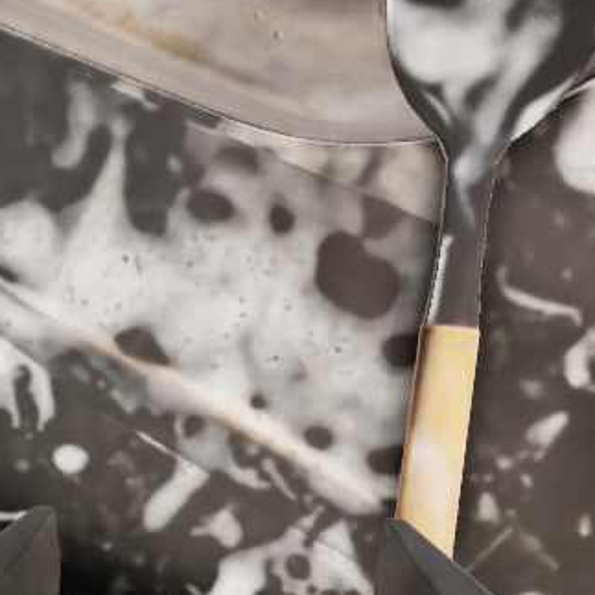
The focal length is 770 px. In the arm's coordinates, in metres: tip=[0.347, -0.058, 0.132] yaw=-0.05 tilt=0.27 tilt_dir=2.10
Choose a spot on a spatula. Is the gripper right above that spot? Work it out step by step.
Spatula: at (529, 32)
Going straight down, the gripper lands at: (288, 319)
Offset right in the image ≈ 0.063 m
Offset up in the image ≈ 0.089 m
Image right, in the arm's axes = (cos(yaw), sin(yaw)) = (cos(-0.05), sin(-0.05)) = (0.999, -0.050)
Image up, in the arm's axes = (-sin(yaw), cos(yaw)) = (0.050, 0.999)
Move = offset right · image right + offset up · image up = 0.063 · (0.999, -0.050) + 0.089 · (0.050, 0.999) = (0.067, 0.086) m
New position = tip + move = (0.347, -0.058) + (0.067, 0.086) = (0.414, 0.028) m
Length of the move = √(0.067² + 0.086²) = 0.109 m
Lined up (within 0.02 m)? 0.109 ≥ 0.02, so no
